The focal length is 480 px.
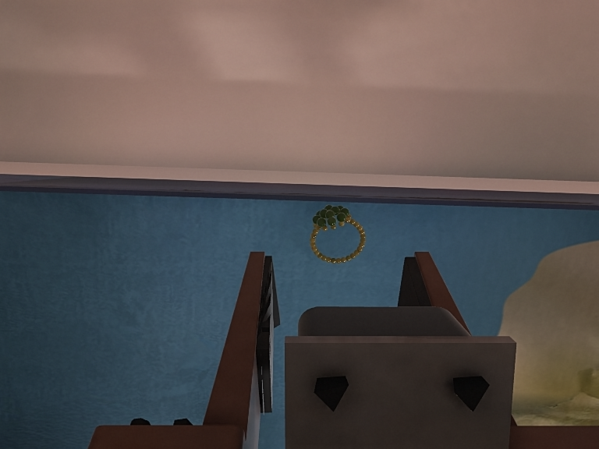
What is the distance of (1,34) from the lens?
16.1 cm

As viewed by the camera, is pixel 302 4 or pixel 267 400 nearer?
pixel 267 400

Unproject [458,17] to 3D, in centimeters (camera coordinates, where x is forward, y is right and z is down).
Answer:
(15.9, 5.2, -6.8)

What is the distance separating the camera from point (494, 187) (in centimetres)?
16.6

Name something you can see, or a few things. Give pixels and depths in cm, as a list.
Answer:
- gold bead ring [344, 214]: 17.4 cm

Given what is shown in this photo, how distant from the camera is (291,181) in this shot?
164mm

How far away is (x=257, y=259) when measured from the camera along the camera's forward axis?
0.452 feet

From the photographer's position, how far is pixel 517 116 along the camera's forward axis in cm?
17.0

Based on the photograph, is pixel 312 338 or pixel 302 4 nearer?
pixel 312 338

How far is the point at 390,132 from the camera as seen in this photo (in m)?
0.172

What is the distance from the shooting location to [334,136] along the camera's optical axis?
0.567 ft

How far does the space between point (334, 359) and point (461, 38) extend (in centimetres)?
14.0

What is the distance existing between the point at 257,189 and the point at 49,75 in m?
0.084

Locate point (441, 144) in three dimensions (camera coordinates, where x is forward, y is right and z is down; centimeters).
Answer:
(17.4, 5.1, -2.9)

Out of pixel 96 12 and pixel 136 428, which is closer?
pixel 136 428

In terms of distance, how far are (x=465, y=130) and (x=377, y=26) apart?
0.156ft

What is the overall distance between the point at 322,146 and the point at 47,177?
9.3 centimetres

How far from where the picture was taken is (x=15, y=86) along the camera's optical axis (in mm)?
167
